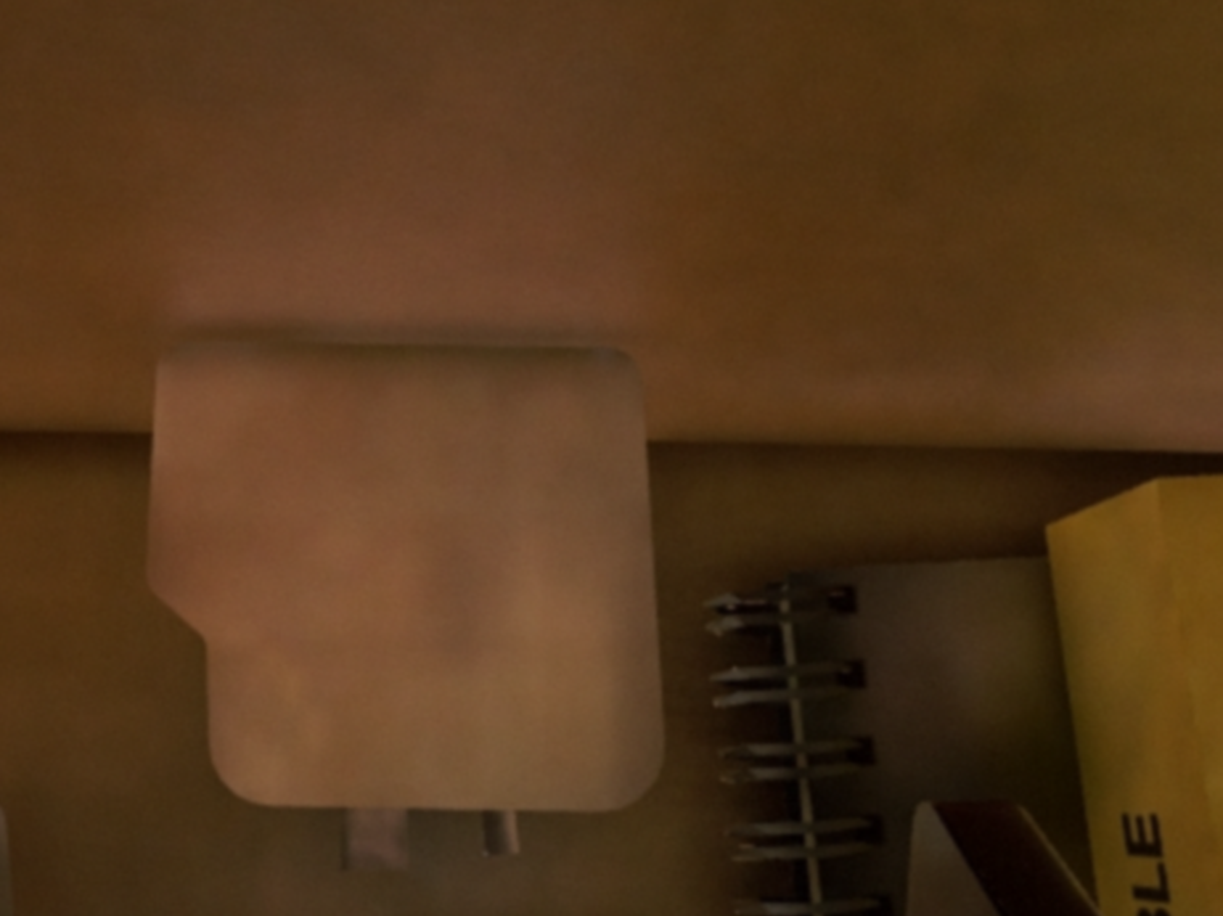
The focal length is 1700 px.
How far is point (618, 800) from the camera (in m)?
0.156
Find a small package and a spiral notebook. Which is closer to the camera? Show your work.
Small package: pixel (363, 567), depth ≈ 16.1 cm
Spiral notebook: pixel (964, 689), depth ≈ 19.1 cm
Depths: 16.1 < 19.1
Answer: small package
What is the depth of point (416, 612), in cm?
16.0
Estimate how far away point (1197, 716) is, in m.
0.162
